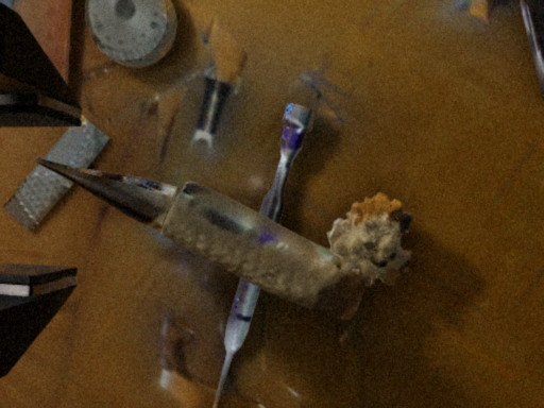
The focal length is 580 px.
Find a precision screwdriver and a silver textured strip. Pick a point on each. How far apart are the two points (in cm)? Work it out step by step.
Precision screwdriver: at (303, 118), depth ≈ 19.6 cm
Silver textured strip: at (39, 203), depth ≈ 21.9 cm
Gap across the image ≈ 10.2 cm
Depth gap = 21.9 - 19.6 = 2.3 cm
Straight-line distance = sqrt(gap across the image^2 + depth gap^2) = sqrt(10.2^2 + 2.3^2) = 10.5 cm
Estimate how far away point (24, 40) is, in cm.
13.4
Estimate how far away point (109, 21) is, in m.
0.207
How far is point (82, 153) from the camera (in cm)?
21.6
